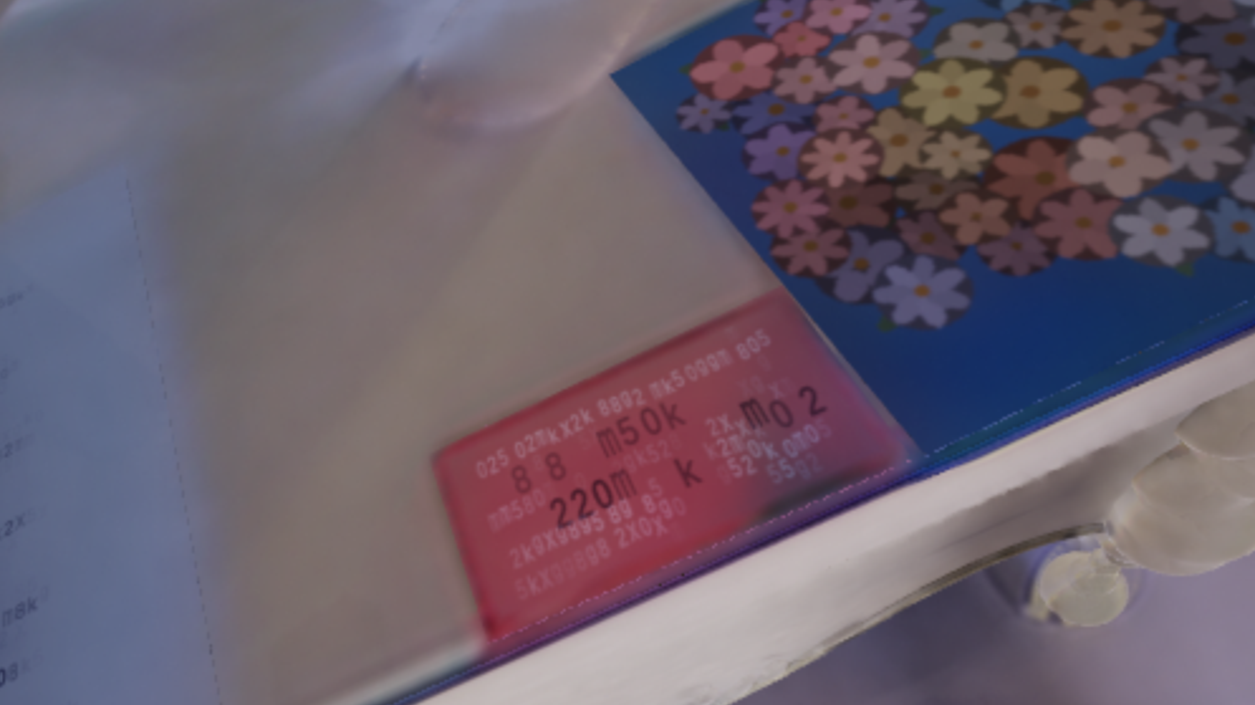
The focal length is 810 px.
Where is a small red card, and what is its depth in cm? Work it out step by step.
Location: (703, 473)
Edge pixels: (455, 543), (848, 372)
Span in pixels = √((848 - 455)² + (543 - 372)²) = 429 px
True span ≈ 9.3 cm
Depth = focal length × true span / span in pixels = 810 × 9.3 / 429 = 17.6 cm
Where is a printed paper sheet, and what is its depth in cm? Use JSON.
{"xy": [16, 579], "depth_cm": 20.2}
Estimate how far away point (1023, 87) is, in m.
0.198
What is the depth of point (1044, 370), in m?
0.165
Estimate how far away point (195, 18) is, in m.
0.303
